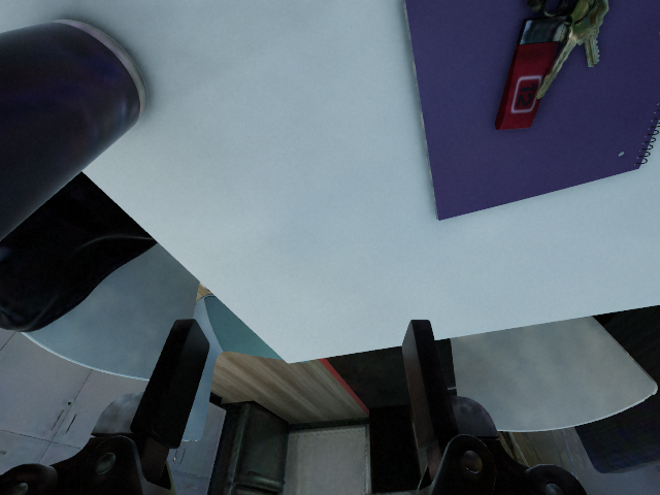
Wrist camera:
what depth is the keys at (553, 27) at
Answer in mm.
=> Roughly 219 mm.
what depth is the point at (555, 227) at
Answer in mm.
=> Roughly 383 mm.
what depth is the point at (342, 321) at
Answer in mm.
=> Roughly 547 mm.
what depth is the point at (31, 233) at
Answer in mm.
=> Roughly 379 mm.
